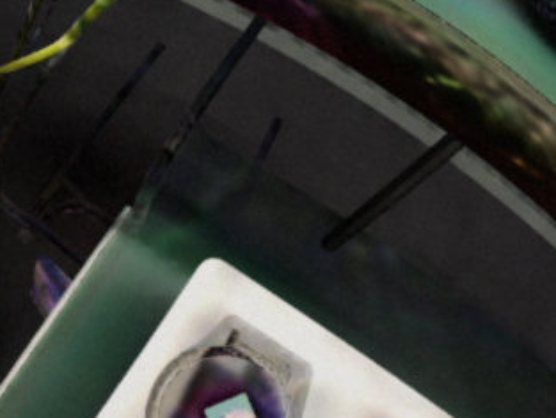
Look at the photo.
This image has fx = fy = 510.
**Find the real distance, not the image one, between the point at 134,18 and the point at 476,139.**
103.2 cm

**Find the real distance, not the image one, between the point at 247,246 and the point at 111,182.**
70.0 cm

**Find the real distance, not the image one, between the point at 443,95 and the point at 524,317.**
105.5 cm

